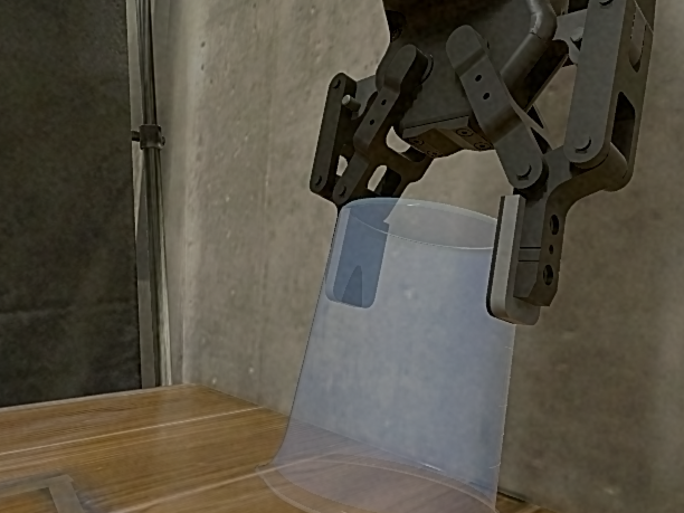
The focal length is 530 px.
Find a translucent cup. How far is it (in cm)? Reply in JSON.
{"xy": [417, 396], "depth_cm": 15.0}
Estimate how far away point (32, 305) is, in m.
0.63
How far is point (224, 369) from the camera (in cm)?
66.8
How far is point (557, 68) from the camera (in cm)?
18.9
